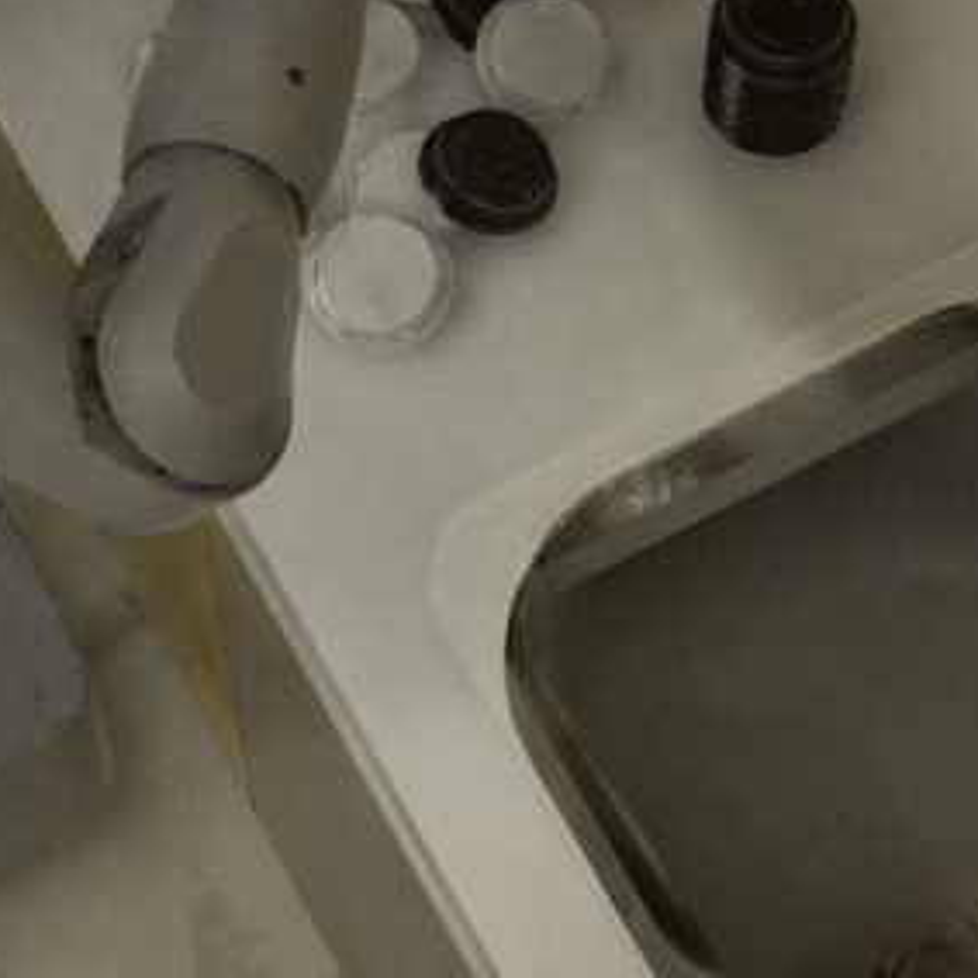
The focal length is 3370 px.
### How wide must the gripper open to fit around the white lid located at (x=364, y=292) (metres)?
0.08 metres

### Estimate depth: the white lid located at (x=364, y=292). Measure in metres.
1.92 metres

